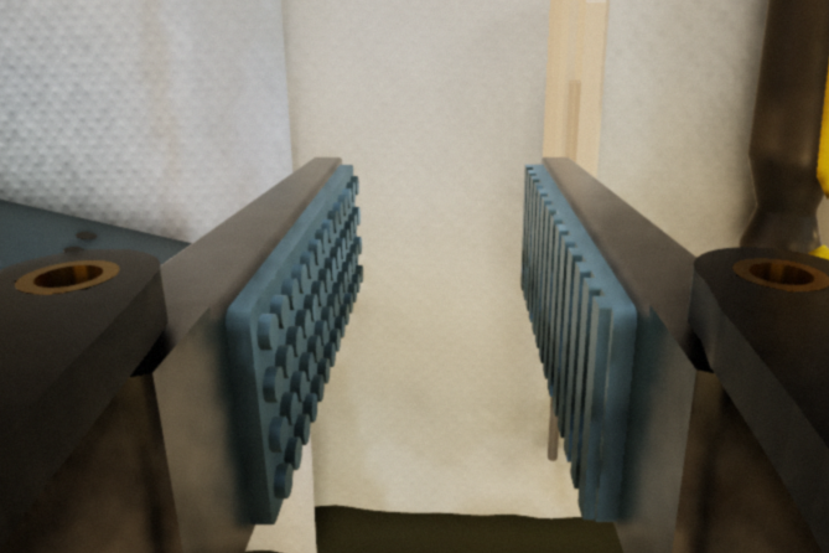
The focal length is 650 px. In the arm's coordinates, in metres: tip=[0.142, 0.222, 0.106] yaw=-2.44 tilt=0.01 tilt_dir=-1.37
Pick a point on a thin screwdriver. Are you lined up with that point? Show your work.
Thin screwdriver: at (571, 118)
Where the gripper would land: (444, 144)
Gap right in the picture ≈ 0.034 m
Gap up in the picture ≈ 0.009 m
Picture right, in the arm's axes = (cos(yaw), sin(yaw)) = (cos(-2.44), sin(-2.44)) = (-0.764, -0.645)
Picture up, in the arm's axes = (-sin(yaw), cos(yaw)) = (0.645, -0.764)
Move = gap right × picture right + gap up × picture up = 0.034 × (-0.764, -0.645) + 0.009 × (0.645, -0.764) = (-0.020, -0.029) m
New position = tip + move = (0.142, 0.222) + (-0.020, -0.029) = (0.122, 0.193) m
Length of the move = √((-0.020)² + (-0.029)²) = 0.035 m
Lined up (within 0.02 m)? 0.035 ≥ 0.02, so no
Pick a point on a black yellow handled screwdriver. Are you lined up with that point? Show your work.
Black yellow handled screwdriver: at (817, 103)
Where the gripper would land: (444, 144)
Gap right in the picture ≈ 0.095 m
Gap up in the picture ≈ 0.014 m
Picture right, in the arm's axes = (cos(yaw), sin(yaw)) = (cos(-2.44), sin(-2.44)) = (-0.764, -0.645)
Picture up, in the arm's axes = (-sin(yaw), cos(yaw)) = (0.645, -0.764)
Move = gap right × picture right + gap up × picture up = 0.095 × (-0.764, -0.645) + 0.014 × (0.645, -0.764) = (-0.064, -0.072) m
New position = tip + move = (0.142, 0.222) + (-0.064, -0.072) = (0.078, 0.150) m
Length of the move = √((-0.064)² + (-0.072)²) = 0.096 m
Lined up (within 0.02 m)? 0.096 ≥ 0.02, so no
